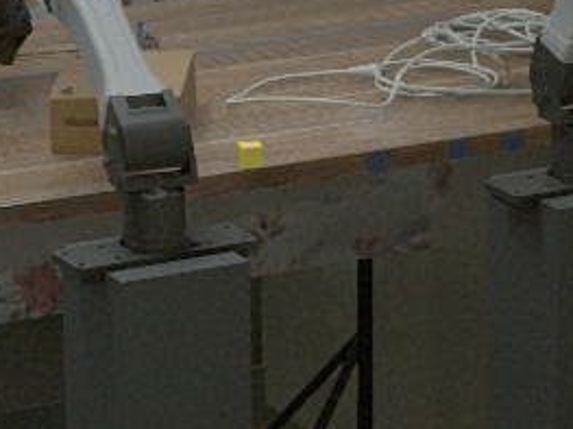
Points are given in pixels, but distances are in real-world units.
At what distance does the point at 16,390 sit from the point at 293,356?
0.48m

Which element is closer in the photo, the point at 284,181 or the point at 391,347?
the point at 284,181

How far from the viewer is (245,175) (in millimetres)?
4048

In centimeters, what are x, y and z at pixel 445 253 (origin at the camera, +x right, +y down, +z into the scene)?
(22.4, 5.5, 533.1)

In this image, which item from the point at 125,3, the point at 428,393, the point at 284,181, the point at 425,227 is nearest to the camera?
the point at 284,181

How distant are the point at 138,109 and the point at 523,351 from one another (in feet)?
1.77

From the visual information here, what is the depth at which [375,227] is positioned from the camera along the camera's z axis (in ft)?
16.59

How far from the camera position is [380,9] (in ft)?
15.53

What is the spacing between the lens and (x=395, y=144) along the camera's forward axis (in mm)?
4134

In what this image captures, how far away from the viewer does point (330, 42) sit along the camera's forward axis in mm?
4574

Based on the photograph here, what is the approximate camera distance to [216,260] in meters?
3.74

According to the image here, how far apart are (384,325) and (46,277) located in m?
0.84

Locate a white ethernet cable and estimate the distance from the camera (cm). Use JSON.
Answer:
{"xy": [232, 101], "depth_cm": 424.7}

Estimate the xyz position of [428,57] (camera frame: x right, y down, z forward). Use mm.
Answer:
(168, -187, 4500)

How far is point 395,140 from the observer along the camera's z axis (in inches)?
163.42

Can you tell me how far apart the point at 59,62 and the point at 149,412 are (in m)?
0.86

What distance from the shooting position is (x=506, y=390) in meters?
4.05
